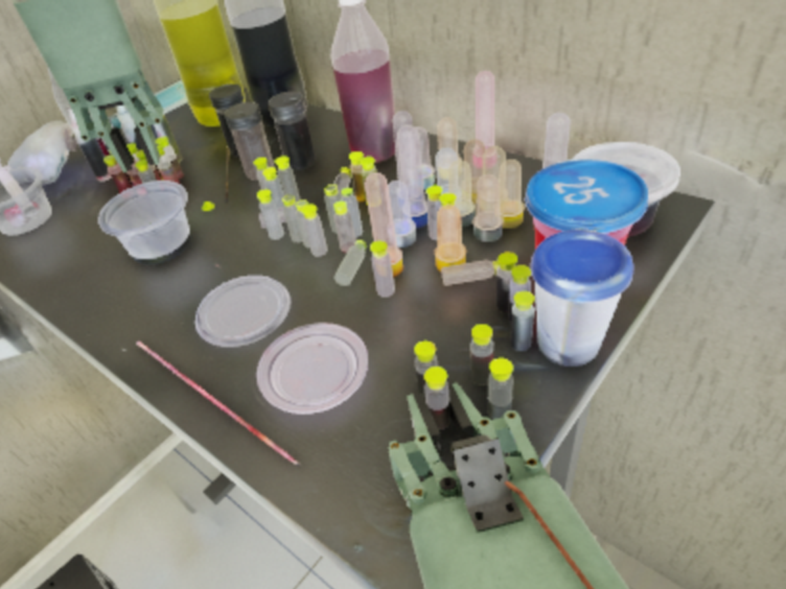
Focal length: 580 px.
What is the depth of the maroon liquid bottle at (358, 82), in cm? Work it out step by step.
Actual size: about 6.5 cm
Edge pixels: (337, 86), (391, 78)
Apparent size = sqrt((391 - 337)^2 + (86 - 78)^2) = 55 px
Depth = focal length * actual size / apparent size = 580 * 6.5 / 55 = 68.5 cm
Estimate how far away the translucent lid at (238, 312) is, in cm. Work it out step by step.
Actual size: about 9.9 cm
Edge pixels: (197, 333), (285, 289)
Apparent size = sqrt((285 - 197)^2 + (333 - 289)^2) = 98 px
Depth = focal length * actual size / apparent size = 580 * 9.9 / 98 = 58.6 cm
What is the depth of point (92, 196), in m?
0.824
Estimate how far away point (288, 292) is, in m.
0.612
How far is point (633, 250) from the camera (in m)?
0.576
